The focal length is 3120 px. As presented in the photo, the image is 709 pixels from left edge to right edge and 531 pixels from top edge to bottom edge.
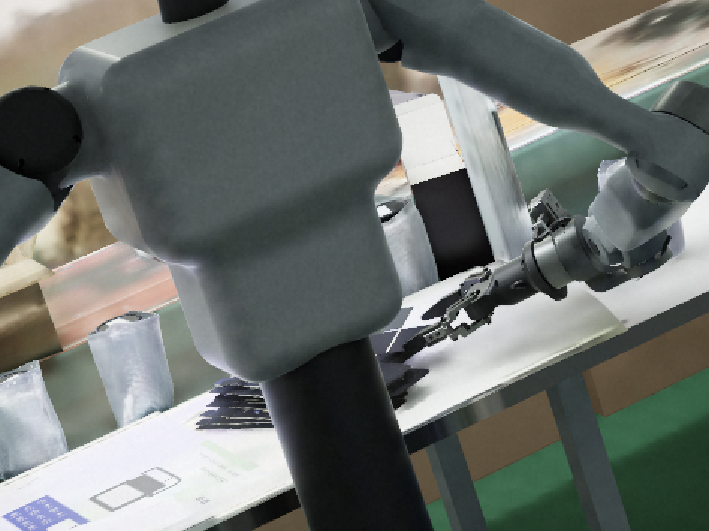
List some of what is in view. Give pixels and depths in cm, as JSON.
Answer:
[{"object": "bagged cylinder", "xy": [117, 353], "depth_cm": 391.6}]

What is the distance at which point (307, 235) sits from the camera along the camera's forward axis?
325.9 cm

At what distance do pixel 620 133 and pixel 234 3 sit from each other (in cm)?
42.4

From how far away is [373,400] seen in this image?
10.964 ft

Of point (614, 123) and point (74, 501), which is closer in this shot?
point (614, 123)

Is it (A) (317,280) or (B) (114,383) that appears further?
(B) (114,383)

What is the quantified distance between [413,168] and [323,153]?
0.909m

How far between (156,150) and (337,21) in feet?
0.766

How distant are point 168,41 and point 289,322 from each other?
327 mm

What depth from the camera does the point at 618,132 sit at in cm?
325.6

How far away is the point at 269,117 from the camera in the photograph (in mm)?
3194

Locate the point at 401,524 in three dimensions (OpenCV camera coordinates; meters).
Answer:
(0.051, 0.280, 3.373)

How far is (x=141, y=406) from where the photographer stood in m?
3.924

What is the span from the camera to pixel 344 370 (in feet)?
10.875

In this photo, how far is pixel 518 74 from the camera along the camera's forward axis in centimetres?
327.6

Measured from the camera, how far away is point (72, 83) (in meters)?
3.205

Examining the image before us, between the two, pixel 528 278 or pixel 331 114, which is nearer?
pixel 331 114

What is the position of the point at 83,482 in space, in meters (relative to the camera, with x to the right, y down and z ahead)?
(-0.325, 0.260, 3.746)
